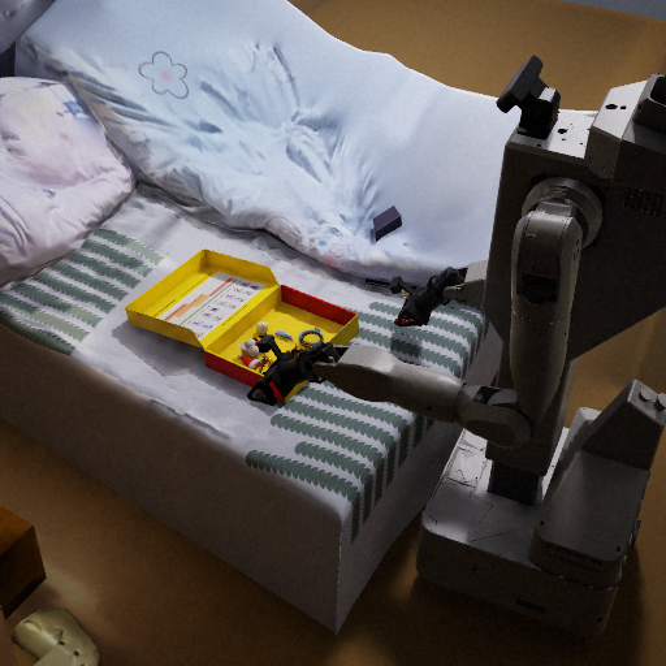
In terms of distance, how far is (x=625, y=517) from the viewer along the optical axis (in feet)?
8.19

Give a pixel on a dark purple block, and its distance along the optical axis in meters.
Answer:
(390,224), 3.141 meters

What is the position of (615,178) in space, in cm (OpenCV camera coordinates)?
(52.6, -28.7, 199.8)

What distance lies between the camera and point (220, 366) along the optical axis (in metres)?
2.77

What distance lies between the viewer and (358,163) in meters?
3.45

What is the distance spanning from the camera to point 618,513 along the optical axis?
250.1cm

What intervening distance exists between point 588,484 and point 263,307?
994 millimetres

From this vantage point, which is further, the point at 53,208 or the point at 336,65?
the point at 336,65

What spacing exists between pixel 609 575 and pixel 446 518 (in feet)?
1.37

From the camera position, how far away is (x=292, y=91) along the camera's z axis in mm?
3703

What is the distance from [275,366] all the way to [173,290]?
2.162 feet

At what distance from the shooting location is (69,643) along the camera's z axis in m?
2.65

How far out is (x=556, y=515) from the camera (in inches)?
99.52

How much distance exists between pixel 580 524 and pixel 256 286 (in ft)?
3.59

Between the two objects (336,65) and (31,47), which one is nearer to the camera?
(31,47)

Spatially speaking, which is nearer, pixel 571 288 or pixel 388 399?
pixel 571 288

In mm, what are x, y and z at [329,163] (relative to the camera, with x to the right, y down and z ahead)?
(-10, -546, 3460)

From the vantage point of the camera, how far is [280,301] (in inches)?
118.79
